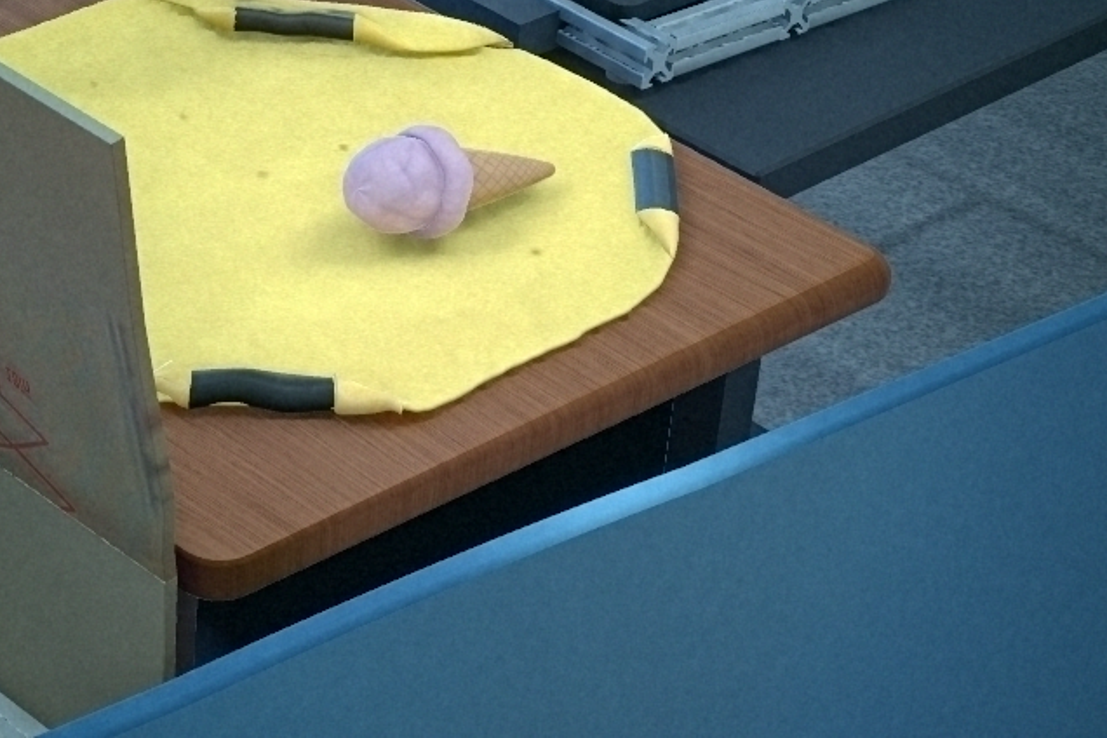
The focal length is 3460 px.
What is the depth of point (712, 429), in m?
1.56
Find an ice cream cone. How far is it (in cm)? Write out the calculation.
Position in the image: (404, 192)
Edges: (417, 125), (464, 212)
Size in the image = √((464 − 417)² + (212 − 125)²) = 99 px
Physical size ≈ 3.7 cm
Depth = focal length × physical size / size in the image = 3460 × 3.7 / 99 = 129.3 cm
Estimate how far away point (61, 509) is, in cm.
112.5
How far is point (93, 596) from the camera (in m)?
1.13
